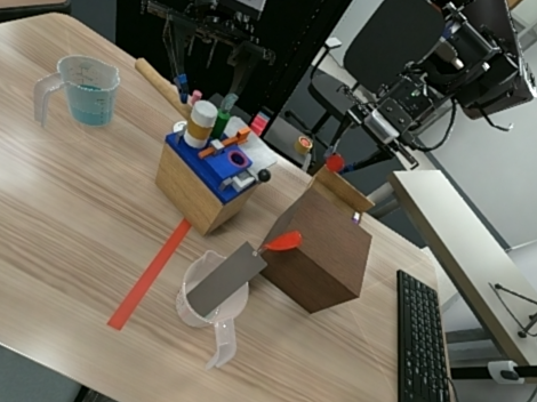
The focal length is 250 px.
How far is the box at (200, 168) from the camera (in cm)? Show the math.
Physical span ≈ 18.2 cm
Endpoints: (166, 134), (240, 208)
Apparent span = √((240 − 166)² + (208 − 134)²) = 105 px
Depth = focal length × physical span / apparent span = 250 × 18.2 / 105 = 43.3 cm
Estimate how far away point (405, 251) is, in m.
0.72
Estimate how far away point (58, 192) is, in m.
0.40
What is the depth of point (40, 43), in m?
0.54
